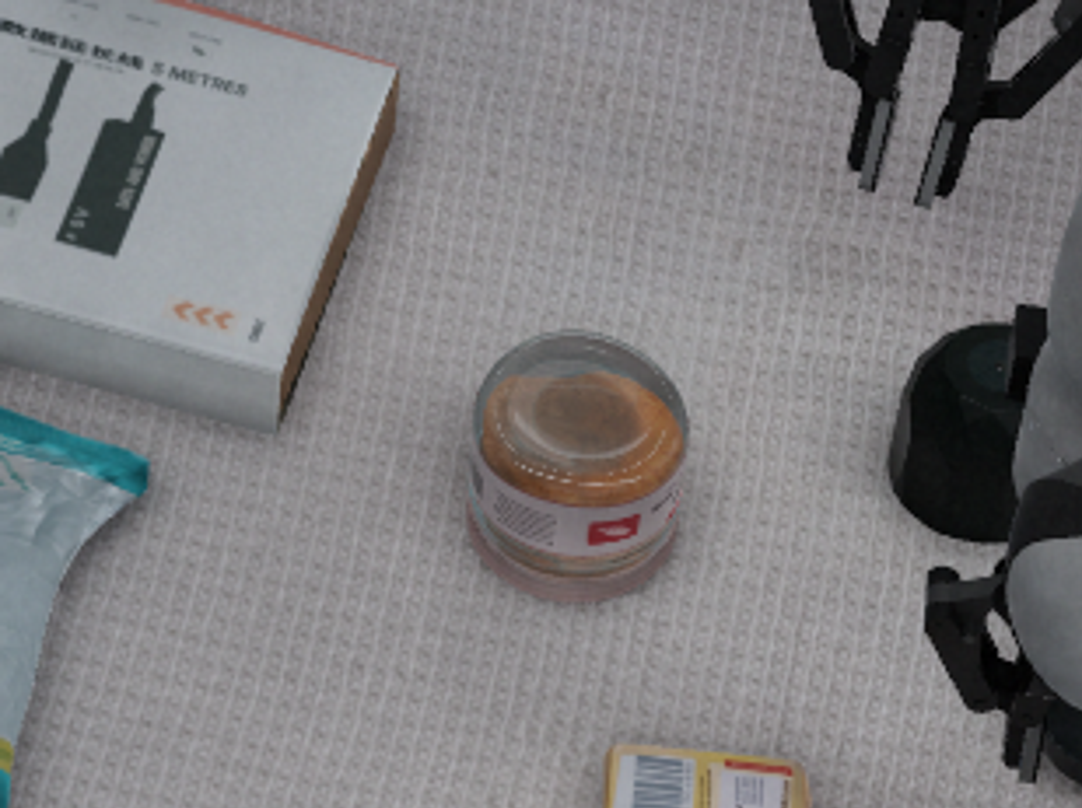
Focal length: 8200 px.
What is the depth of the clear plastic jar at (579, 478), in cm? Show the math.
True size: about 9.7 cm
Endpoints: (579, 328), (579, 577)
Size in pixels = 577 - 328 = 249 px
Distance = focal length * true size / size in pixels = 8200 * 9.7 / 249 = 319.4 cm
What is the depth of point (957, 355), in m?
3.216
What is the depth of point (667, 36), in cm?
338.7
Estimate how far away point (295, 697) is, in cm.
315.1
